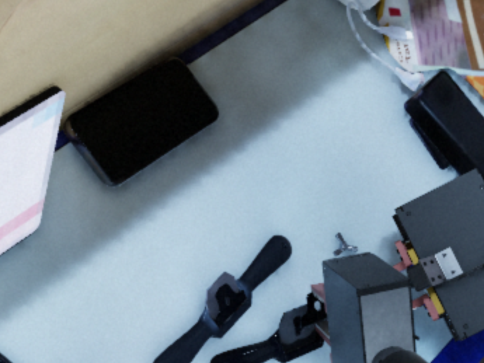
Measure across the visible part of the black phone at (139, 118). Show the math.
True size: about 7.6 cm
Endpoints: (118, 86), (164, 155)
Size in the image = sqrt((164 - 118)^2 + (155 - 86)^2) = 83 px
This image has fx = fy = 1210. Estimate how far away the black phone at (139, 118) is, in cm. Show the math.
Distance from the camera = focal length * true size / size in the image = 1210 * 7.6 / 83 = 110.8 cm
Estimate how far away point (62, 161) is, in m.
1.061
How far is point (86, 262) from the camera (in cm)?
103.7
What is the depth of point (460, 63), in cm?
138.0
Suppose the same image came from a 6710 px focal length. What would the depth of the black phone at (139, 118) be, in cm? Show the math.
Distance from the camera = focal length * true size / size in the image = 6710 * 7.6 / 83 = 614.4 cm
